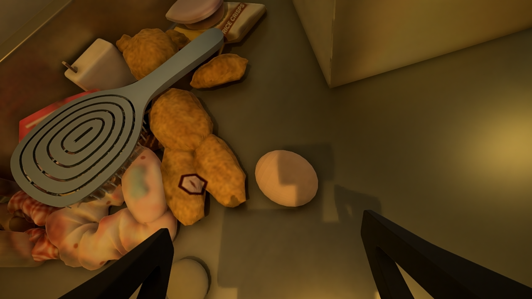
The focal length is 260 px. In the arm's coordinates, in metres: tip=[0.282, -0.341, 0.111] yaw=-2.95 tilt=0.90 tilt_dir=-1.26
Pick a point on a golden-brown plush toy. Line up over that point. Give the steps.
Golden-brown plush toy: pixel (187, 168)
Going straight down, the gripper lands at: (292, 246)
Error right in the image ≈ -0.087 m
Error up in the image ≈ 0.072 m
Image right, in the arm's axes = (cos(yaw), sin(yaw)) = (cos(-2.95), sin(-2.95)) = (-0.982, -0.190)
Image up, in the arm's axes = (-sin(yaw), cos(yaw)) = (0.190, -0.982)
Move = error right × image right + error up × image up = -0.087 × (-0.982, -0.190) + 0.072 × (0.190, -0.982) = (0.099, -0.054) m
Target = tip + move = (0.282, -0.341) + (0.099, -0.054) = (0.381, -0.395) m
Distance to move = √(0.099² + (-0.054)²) = 0.113 m
Lined up before moving (within 0.02 m)? 0.113 ≥ 0.02, so no
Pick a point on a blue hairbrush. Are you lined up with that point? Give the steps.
Blue hairbrush: pixel (43, 136)
Going straight down, the gripper lands at: (292, 246)
Error right in the image ≈ -0.204 m
Error up in the image ≈ 0.103 m
Image right, in the arm's axes = (cos(yaw), sin(yaw)) = (cos(-2.95), sin(-2.95)) = (-0.982, -0.190)
Image up, in the arm's axes = (-sin(yaw), cos(yaw)) = (0.190, -0.982)
Move = error right × image right + error up × image up = -0.204 × (-0.982, -0.190) + 0.103 × (0.190, -0.982) = (0.220, -0.062) m
Target = tip + move = (0.282, -0.341) + (0.220, -0.062) = (0.502, -0.403) m
Distance to move = √(0.220² + (-0.062)²) = 0.229 m
Lined up (within 0.02 m)? 0.229 ≥ 0.02, so no
